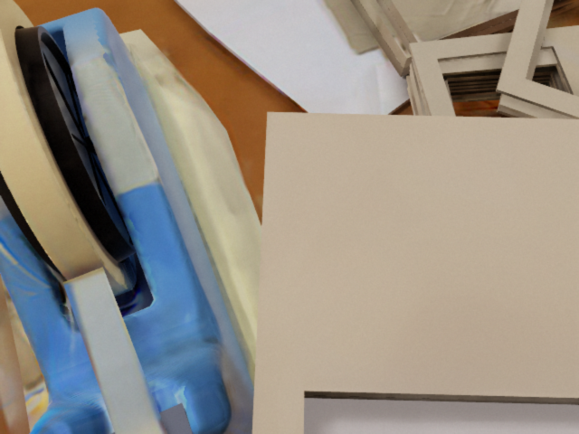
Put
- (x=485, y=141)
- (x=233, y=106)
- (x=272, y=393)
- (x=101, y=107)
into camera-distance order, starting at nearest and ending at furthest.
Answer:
(x=272, y=393)
(x=485, y=141)
(x=101, y=107)
(x=233, y=106)

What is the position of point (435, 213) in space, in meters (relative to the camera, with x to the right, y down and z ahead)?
(0.030, -0.001, 0.114)

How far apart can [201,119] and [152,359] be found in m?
0.130

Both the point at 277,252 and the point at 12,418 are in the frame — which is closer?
the point at 277,252

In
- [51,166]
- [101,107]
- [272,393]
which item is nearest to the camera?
[272,393]

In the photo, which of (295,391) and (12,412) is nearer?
(295,391)

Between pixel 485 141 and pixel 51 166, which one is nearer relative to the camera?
pixel 485 141

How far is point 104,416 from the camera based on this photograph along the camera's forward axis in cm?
14.4

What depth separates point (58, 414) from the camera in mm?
152

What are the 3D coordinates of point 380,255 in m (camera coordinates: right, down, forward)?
(0.018, 0.008, 0.111)

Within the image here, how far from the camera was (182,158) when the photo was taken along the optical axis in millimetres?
255

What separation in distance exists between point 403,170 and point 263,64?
7.02 inches

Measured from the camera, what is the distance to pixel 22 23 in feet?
0.607

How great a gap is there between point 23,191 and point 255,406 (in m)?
0.088

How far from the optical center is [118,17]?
29.5 centimetres

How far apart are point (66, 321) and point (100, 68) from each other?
89 millimetres

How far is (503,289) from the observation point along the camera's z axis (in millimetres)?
108

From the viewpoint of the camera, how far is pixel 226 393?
0.476ft

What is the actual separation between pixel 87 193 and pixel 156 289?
40 millimetres

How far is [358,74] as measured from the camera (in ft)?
0.908

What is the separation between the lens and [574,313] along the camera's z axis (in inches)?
4.19

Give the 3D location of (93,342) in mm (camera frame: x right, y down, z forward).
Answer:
(-54, 34, 151)

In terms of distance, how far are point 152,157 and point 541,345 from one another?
0.138 meters
